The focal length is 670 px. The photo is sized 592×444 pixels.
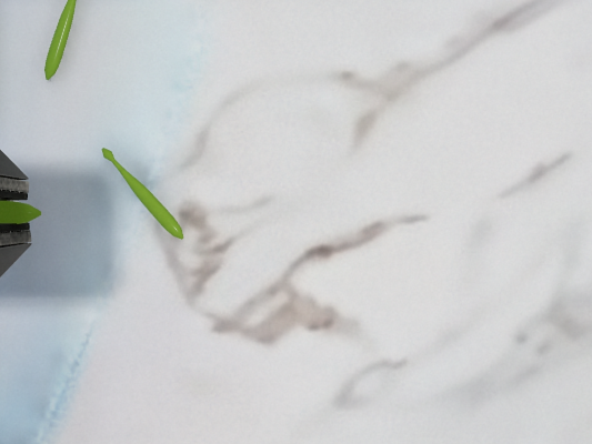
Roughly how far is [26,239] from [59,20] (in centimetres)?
12.3

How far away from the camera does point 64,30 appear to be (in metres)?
0.253

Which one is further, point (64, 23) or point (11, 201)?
point (64, 23)

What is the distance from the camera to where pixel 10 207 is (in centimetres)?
15.9

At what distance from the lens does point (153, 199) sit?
9.91 inches

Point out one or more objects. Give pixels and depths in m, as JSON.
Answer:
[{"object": "green soft lure", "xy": [57, 39], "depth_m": 0.253}]

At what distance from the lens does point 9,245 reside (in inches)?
6.07

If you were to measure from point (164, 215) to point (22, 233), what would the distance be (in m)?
0.090

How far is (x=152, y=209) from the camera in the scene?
25.1 centimetres

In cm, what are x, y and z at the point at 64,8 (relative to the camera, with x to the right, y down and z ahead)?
(-8.7, -8.1, 25.3)

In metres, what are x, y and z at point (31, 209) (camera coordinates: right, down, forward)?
(-0.062, -0.003, 0.159)

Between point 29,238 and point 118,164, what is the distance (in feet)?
0.303

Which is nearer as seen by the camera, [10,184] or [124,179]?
[10,184]

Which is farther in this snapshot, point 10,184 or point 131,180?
point 131,180

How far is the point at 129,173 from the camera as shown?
0.832 feet

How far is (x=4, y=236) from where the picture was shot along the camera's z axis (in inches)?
6.08

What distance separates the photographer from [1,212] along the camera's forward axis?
15.8 centimetres
